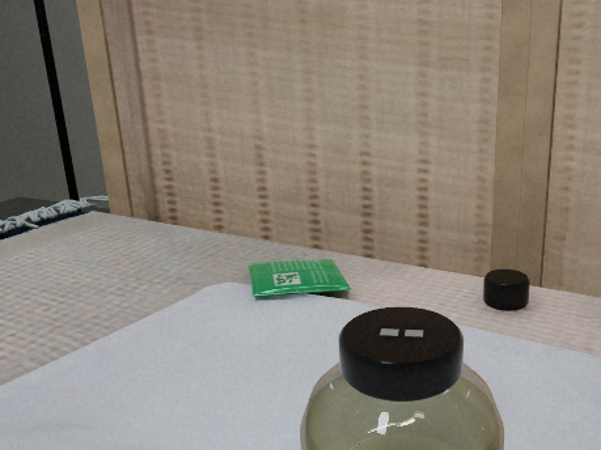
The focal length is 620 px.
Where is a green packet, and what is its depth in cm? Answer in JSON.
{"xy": [273, 281], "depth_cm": 51.1}
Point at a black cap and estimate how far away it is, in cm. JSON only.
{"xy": [508, 284], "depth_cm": 47.4}
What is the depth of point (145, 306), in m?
0.506
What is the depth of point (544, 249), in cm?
67.8
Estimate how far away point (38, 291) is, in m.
0.540
